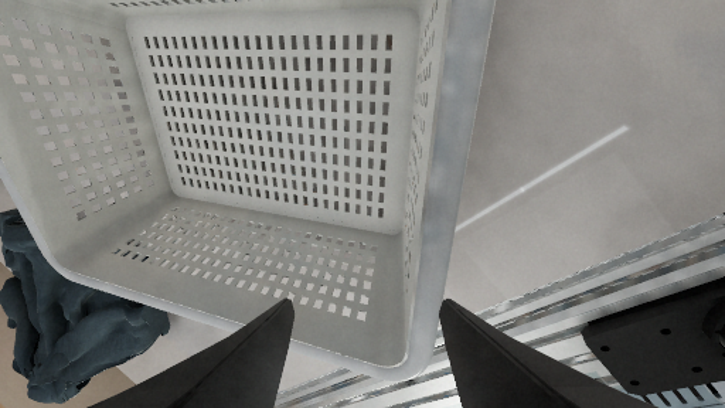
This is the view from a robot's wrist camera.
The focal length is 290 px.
How far is pixel (x=426, y=250) located from the white plastic basket near (x=428, y=179)?
34 millimetres.
How far is pixel (x=642, y=61) located from pixel (x=577, y=305)?
197 millimetres.
How far is pixel (x=40, y=313) located from pixel (x=143, y=269)?
297 millimetres.
How far is pixel (x=592, y=344) located from pixel (x=116, y=12)?
472 millimetres.
depth of the white plastic basket near (x=428, y=179)
123 millimetres.
